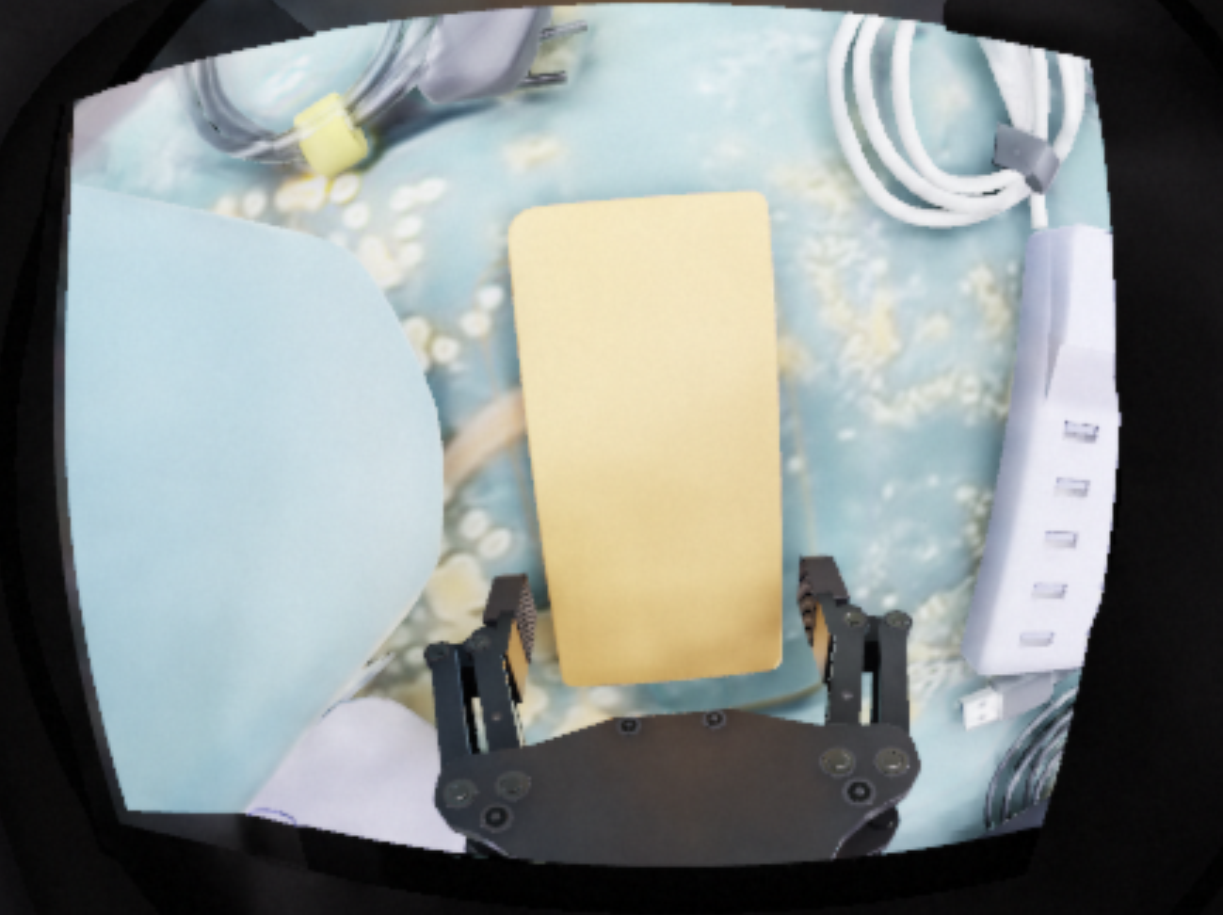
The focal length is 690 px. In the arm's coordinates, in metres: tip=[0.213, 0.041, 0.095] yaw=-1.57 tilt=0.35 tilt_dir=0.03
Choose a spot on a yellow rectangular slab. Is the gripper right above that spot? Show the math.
Yellow rectangular slab: pixel (600, 357)
Spot straight below the gripper: (664, 573)
Offset right in the image ≈ -0.013 m
Offset up in the image ≈ 0.060 m
Image right, in the arm's axes = (cos(yaw), sin(yaw)) = (cos(-1.57), sin(-1.57)) = (0.001, -1.000)
Image up, in the arm's axes = (-sin(yaw), cos(yaw)) = (1.000, 0.001)
Move = offset right · image right + offset up · image up = -0.013 · (0.001, -1.000) + 0.060 · (1.000, 0.001) = (0.060, 0.013) m
Target = tip + move = (0.213, 0.041) + (0.060, 0.013) = (0.273, 0.054) m
Distance to move = √(0.060² + 0.013²) = 0.061 m
Lined up (within 0.02 m)? 0.061 ≥ 0.02, so no
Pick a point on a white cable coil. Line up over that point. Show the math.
White cable coil: pixel (1026, 86)
Spot straight below the gripper: (664, 573)
Offset right in the image ≈ 0.113 m
Offset up in the image ≈ 0.131 m
Image right, in the arm's axes = (cos(yaw), sin(yaw)) = (cos(-1.57), sin(-1.57)) = (0.001, -1.000)
Image up, in the arm's axes = (-sin(yaw), cos(yaw)) = (1.000, 0.001)
Move = offset right · image right + offset up · image up = 0.113 · (0.001, -1.000) + 0.131 · (1.000, 0.001) = (0.131, -0.113) m
Target = tip + move = (0.213, 0.041) + (0.131, -0.113) = (0.344, -0.072) m
Distance to move = √(0.131² + (-0.113)²) = 0.173 m
Lined up already (within 0.02 m)? 0.173 ≥ 0.02, so no
